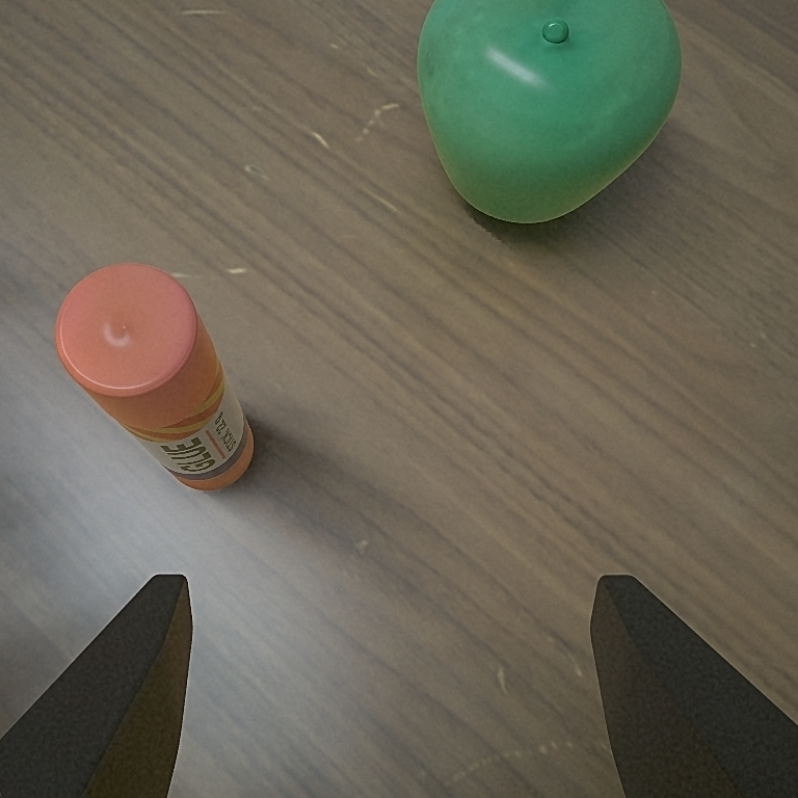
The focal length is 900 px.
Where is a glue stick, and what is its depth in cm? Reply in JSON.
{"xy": [198, 442], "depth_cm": 21.1}
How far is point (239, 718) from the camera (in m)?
0.25
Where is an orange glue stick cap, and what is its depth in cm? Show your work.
Pixel: (129, 342)
Opposite edges: (79, 283), (200, 405)
Apparent size = √((200 − 79)² + (405 − 283)²) = 172 px
Real size ≈ 3.5 cm
Distance from the camera = focal length × real size ÷ apparent size = 900 × 3.5 ÷ 172 = 18.3 cm
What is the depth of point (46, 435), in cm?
27.0
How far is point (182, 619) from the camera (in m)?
0.11
